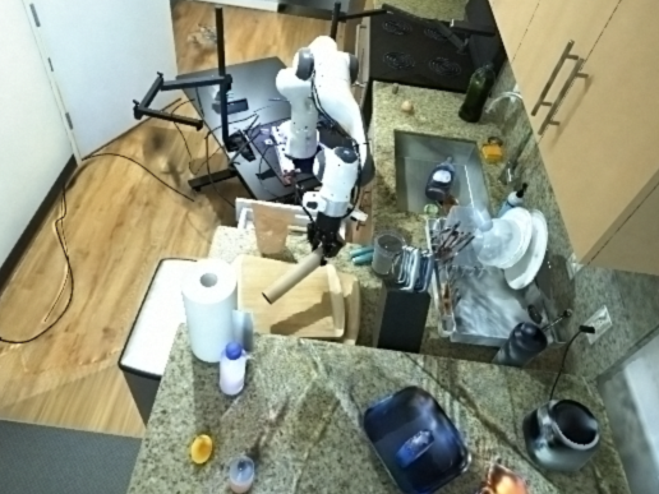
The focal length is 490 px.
<question>Okay, the dark cylinder at column 524, row 337 versus the dark green bottle at column 479, row 87: which one's closer to the camera?</question>
<answer>the dark cylinder</answer>
<question>So how far away from us is the dark blue container at column 451, row 457 in this picture? (in m)</question>
<answer>1.22 meters</answer>
<question>What's the distance from my viewpoint to the paper towel roll at column 217, row 285? (in m)</question>
<answer>1.12 meters</answer>
<question>How far off is the black knife block at column 396, row 326 from the dark cylinder at column 524, row 337? (in m)</question>
<answer>0.34 meters</answer>
